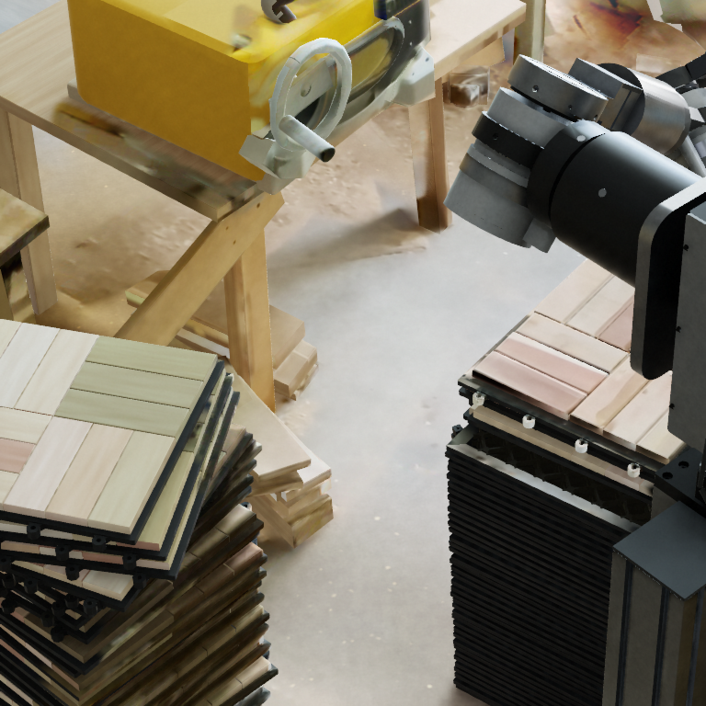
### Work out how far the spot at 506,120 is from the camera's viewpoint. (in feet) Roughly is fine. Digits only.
7

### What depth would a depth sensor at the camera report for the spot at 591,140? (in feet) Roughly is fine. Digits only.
7

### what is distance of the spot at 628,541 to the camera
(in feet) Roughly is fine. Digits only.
6

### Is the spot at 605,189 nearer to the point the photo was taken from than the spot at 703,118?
yep

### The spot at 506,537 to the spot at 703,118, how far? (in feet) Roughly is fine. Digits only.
2

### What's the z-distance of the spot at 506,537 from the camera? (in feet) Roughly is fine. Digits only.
9

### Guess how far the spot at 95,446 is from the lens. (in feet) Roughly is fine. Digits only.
8

